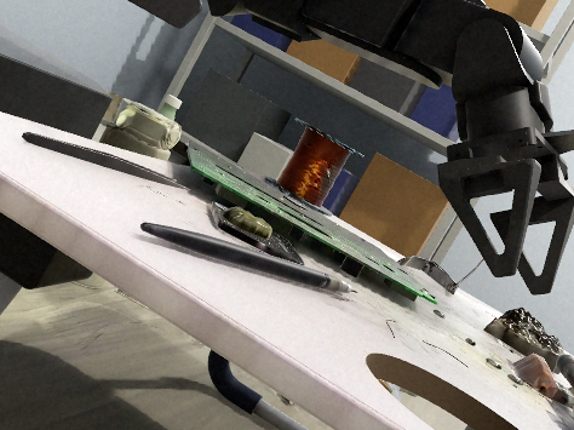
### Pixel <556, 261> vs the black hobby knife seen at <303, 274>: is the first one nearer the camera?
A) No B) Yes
A

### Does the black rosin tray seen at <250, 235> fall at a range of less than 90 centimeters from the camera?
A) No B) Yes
B

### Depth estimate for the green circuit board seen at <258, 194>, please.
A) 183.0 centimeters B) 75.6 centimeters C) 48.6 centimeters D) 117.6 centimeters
C

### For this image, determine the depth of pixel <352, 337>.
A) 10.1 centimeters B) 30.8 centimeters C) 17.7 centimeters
B

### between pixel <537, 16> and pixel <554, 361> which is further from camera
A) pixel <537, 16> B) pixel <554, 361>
A

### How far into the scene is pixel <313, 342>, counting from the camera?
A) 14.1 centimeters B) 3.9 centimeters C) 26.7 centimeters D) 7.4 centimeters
C

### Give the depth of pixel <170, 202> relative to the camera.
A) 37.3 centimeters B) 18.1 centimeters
A

